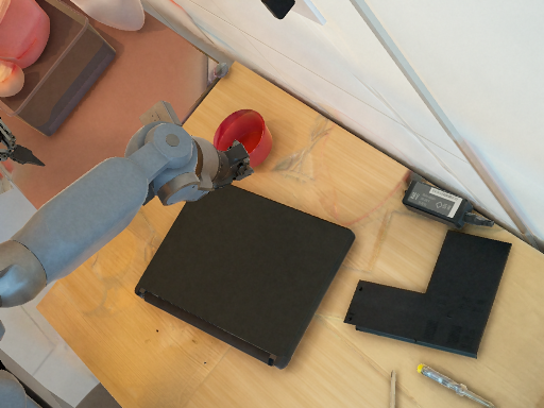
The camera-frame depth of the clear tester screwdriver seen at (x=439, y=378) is 1.39 m.
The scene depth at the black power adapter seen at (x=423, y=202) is 1.51 m.
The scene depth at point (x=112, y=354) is 1.72 m.
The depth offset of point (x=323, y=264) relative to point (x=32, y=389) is -0.23 m.
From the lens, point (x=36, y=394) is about 1.79 m away.
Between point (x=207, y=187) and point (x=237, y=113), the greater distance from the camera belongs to point (x=237, y=113).
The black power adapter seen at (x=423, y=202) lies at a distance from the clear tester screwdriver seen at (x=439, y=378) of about 0.27 m.
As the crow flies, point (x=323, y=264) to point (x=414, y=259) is 0.14 m.
